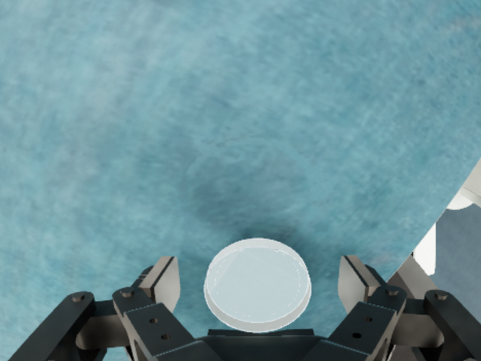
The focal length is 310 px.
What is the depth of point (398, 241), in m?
0.170
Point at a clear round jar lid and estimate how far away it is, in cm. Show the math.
Position in the image: (259, 272)
Endpoints: (204, 285), (311, 285)
Size in the image = 311 - 204 = 107 px
Actual size ≈ 6.3 cm
Distance = focal length · actual size / size in the image = 310 · 6.3 / 107 = 18.3 cm
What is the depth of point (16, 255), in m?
0.179
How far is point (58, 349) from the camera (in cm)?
7.3
